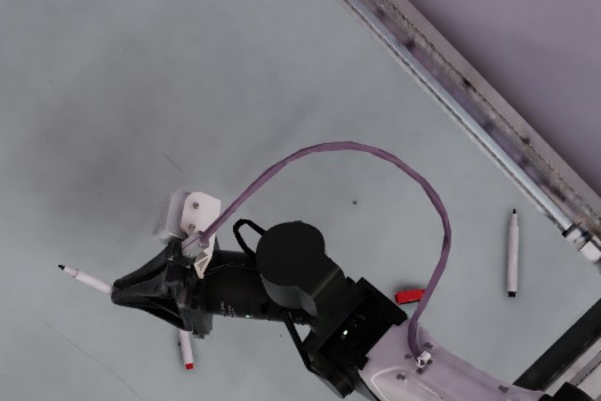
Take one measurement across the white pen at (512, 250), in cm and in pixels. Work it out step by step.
Physical size ≈ 8.8 cm
Edge pixels: (511, 296), (514, 209)
Size in pixels = sqrt((514 - 511)^2 + (296 - 209)^2) = 87 px
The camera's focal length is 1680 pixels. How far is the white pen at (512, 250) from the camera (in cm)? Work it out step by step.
Distance from the camera = focal length * physical size / size in pixels = 1680 * 8.8 / 87 = 169.9 cm
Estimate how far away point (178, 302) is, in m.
1.417
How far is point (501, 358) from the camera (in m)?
1.662
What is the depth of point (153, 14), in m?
1.705
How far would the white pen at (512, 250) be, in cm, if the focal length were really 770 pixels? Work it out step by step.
Distance from the camera = focal length * physical size / size in pixels = 770 * 8.8 / 87 = 77.9 cm
